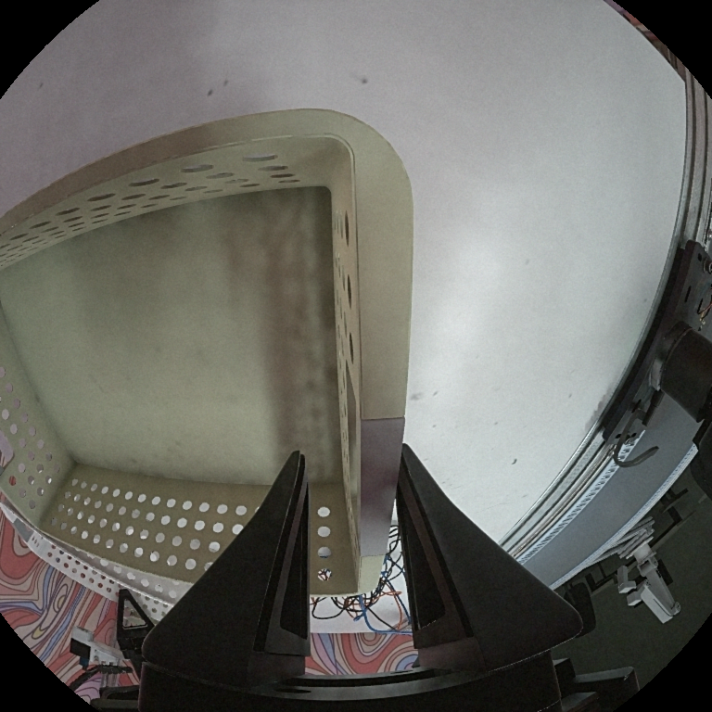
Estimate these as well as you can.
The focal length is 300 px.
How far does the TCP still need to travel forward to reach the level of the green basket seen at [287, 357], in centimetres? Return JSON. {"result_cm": 6.5}
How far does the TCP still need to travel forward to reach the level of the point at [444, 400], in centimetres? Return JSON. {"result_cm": 6.5}
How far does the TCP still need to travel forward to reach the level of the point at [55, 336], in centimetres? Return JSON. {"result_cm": 6.6}
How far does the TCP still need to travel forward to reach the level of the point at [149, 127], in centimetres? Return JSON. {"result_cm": 7.8}
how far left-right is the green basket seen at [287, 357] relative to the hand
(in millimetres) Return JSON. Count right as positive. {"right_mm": -29}
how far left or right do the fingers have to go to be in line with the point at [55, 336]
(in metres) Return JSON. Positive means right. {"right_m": -0.199}
